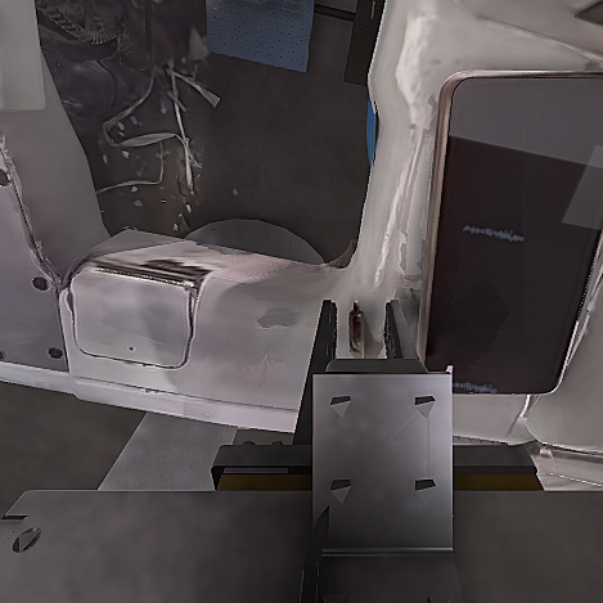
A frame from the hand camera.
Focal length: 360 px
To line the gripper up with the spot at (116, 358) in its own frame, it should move 14.7 cm left and 4.0 cm down.
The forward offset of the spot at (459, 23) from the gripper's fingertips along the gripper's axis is 1.4 cm.
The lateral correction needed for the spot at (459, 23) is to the right.
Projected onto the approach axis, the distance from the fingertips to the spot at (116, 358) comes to 2.0 cm.
